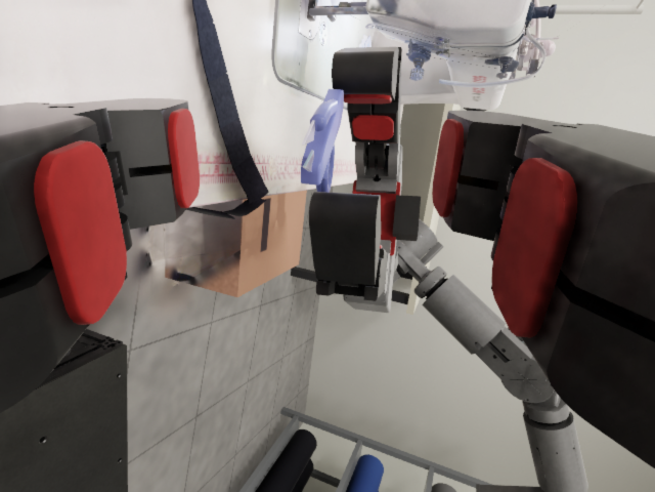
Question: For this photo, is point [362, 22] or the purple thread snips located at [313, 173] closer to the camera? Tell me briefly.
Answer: The purple thread snips located at [313, 173], it seems.

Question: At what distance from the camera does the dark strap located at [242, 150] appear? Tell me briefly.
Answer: Somewhere near 13.1 inches.

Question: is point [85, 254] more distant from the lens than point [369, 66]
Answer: no

